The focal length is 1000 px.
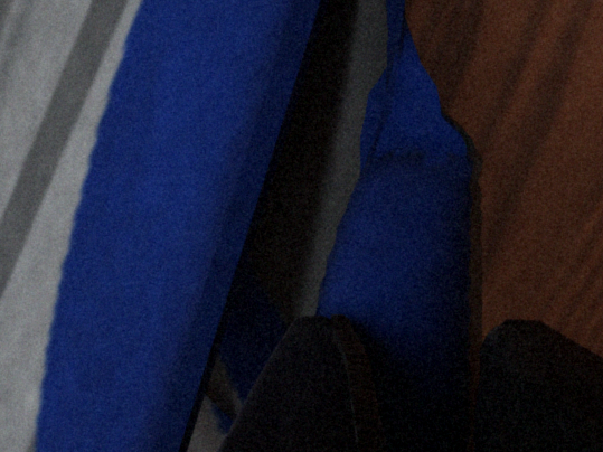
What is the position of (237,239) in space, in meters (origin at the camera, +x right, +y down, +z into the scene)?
(-0.006, 0.001, 0.093)

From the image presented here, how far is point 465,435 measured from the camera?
8.7 cm

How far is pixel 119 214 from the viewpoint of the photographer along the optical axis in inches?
4.18

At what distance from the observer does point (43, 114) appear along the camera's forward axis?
0.122 m

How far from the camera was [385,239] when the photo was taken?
0.083m

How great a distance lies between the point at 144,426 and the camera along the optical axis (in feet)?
0.314

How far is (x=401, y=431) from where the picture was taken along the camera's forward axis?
0.079 m

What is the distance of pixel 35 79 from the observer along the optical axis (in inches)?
4.95

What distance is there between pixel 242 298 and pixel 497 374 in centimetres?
6.0

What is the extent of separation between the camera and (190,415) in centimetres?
9.5

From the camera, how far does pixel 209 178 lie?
0.096m

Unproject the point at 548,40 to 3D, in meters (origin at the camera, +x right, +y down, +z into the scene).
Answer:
(0.044, -0.033, 0.179)

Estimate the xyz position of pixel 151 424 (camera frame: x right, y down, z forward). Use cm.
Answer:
(-1.4, 1.9, 9.5)
